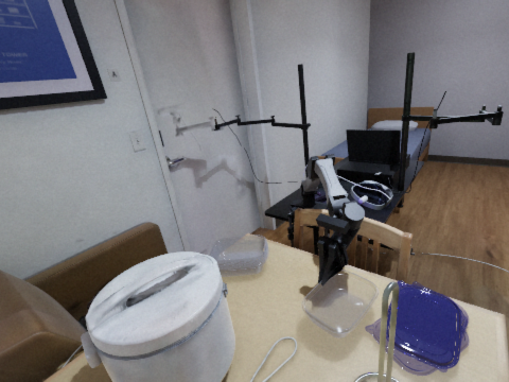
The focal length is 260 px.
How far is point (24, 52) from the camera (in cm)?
104.2
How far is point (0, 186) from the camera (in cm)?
106.0
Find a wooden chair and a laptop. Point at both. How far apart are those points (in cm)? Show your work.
Wooden chair: pixel (385, 233), depth ≈ 93.3 cm
Laptop: pixel (372, 144), depth ≈ 169.5 cm
Gap in the image plane ≈ 50.3 cm
Depth gap = 169.5 − 93.3 = 76.2 cm
Distance = √(gap in the image plane² + depth gap²) = √(50.3² + 76.2²) = 91.3 cm
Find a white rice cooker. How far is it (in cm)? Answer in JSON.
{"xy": [165, 327], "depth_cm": 45.3}
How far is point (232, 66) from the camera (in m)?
2.115
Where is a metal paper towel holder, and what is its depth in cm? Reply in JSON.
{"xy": [380, 379], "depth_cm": 46.2}
